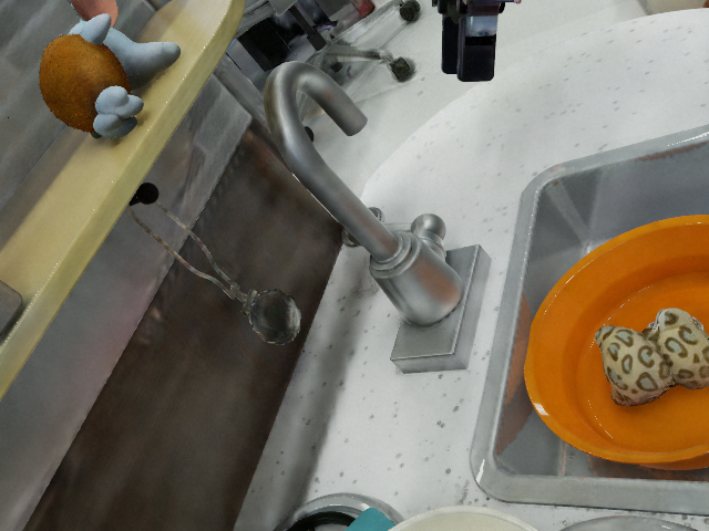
1. Between pixel <377, 81> and the tap spout seen at <326, 87>, which is further from where the shot was taken?
pixel <377, 81>
2. How much farther away does the chair seen at <330, 52> sit than the faucet seen at <424, 280>? (Unit: millimetres) Number only.
1825
3. does the camera sit more than 400 millimeters from pixel <108, 210>
no
4. Distance of pixel <156, 226> from camera < 190 millimeters?
no
